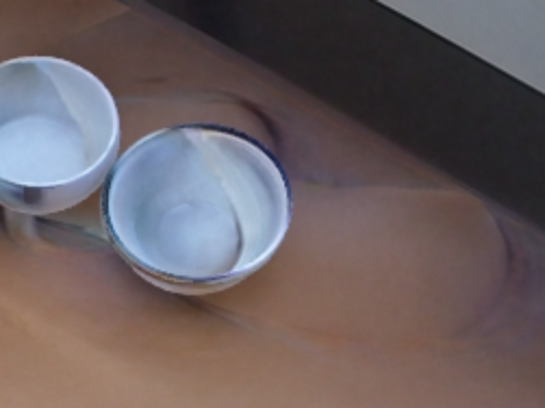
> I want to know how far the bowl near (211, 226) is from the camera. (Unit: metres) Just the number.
1.65
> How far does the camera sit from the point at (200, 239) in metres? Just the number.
1.65
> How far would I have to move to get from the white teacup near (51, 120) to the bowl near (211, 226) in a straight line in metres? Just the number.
0.14
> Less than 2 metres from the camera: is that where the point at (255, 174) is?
Yes.
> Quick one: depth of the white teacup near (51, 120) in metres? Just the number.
1.70
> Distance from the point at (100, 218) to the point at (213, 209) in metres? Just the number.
0.09
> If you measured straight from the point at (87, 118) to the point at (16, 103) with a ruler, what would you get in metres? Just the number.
0.05
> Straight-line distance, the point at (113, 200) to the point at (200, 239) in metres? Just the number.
0.07
